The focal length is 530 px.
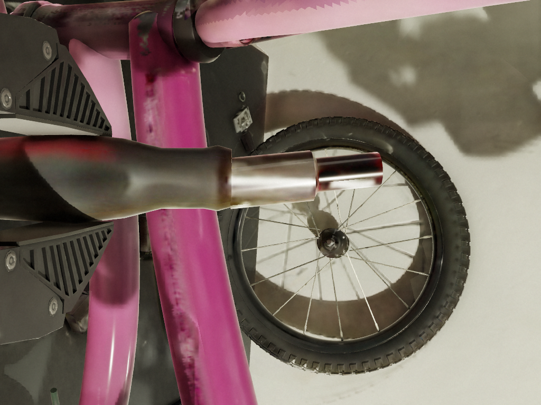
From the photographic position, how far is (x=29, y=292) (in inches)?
5.76

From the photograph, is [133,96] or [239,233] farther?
[239,233]

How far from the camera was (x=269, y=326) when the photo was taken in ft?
2.628

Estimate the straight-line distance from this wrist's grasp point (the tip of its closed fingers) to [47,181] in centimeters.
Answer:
2.4

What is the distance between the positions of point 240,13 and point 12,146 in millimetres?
120

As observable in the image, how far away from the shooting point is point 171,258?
0.309m

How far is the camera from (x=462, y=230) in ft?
2.496

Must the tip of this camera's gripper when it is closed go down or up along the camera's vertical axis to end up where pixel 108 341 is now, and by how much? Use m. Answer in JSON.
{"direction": "down", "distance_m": 0.103}

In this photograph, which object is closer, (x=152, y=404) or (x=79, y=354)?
(x=79, y=354)

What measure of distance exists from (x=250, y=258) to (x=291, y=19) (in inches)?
29.10

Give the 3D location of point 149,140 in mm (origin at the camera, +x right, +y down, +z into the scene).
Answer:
(-73, -38, 319)

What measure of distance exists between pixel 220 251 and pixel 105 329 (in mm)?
101

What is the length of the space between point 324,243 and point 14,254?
2.153 ft

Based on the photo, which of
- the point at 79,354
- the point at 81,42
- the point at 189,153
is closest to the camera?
the point at 189,153

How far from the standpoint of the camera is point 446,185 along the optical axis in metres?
0.772

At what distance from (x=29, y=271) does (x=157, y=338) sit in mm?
632

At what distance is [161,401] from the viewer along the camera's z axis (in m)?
0.755

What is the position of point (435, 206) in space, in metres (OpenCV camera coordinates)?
(0.244, 0.006, 0.782)

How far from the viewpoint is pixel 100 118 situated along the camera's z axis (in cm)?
19.3

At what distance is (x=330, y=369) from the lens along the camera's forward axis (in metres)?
0.777

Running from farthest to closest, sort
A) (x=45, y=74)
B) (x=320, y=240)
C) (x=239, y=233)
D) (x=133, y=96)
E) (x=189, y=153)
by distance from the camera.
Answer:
(x=239, y=233), (x=320, y=240), (x=133, y=96), (x=189, y=153), (x=45, y=74)

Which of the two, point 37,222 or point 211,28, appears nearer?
point 211,28

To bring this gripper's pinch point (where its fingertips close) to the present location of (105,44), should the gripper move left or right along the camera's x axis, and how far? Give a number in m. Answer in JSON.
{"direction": "left", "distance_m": 0.035}

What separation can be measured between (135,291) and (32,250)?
22.4 centimetres

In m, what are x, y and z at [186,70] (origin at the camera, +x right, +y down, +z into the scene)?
(-0.052, -0.082, 0.327)

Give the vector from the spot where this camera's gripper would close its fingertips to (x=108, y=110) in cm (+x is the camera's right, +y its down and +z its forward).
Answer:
(-3.6, -5.4, 15.4)

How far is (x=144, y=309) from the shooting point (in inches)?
28.53
